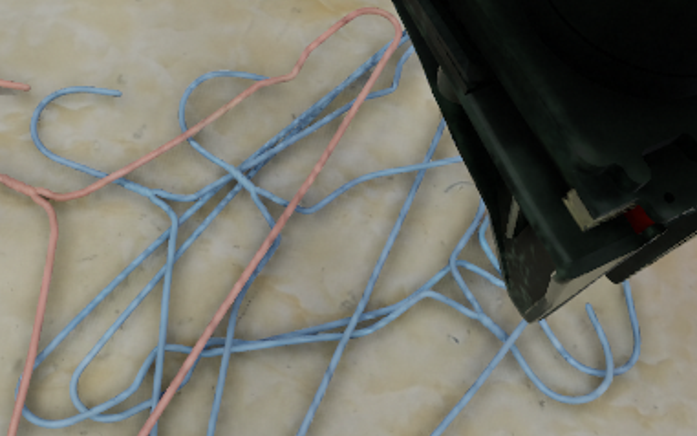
Input: Is the spot at pixel <443, 354> in excess of 9 inches from the lens? True or false?
Output: True
Input: Is the pink hanger located at <28, 191> in excess of 40 inches from the lens? True or false?
Output: False
Input: Is the blue hanger located at <408, 303> in excess of 32 inches from the lens? True or false?
Output: False
